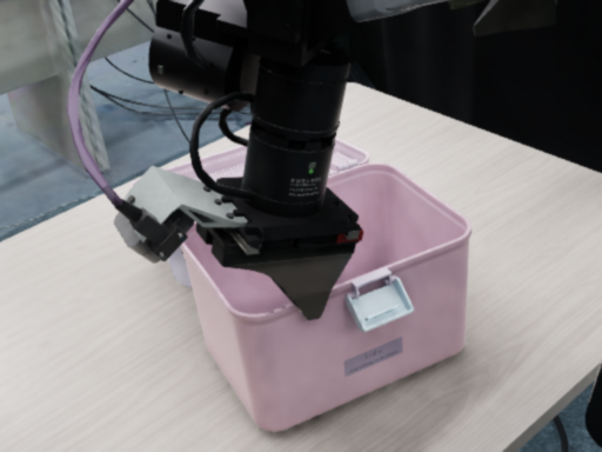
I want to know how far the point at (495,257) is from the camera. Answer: Roughly 87.2 centimetres.
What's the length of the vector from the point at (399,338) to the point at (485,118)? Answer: I'd say 121.0 centimetres.
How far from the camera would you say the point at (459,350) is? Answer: Somewhere near 74.7 centimetres.
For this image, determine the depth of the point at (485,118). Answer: Depth: 182.2 centimetres.
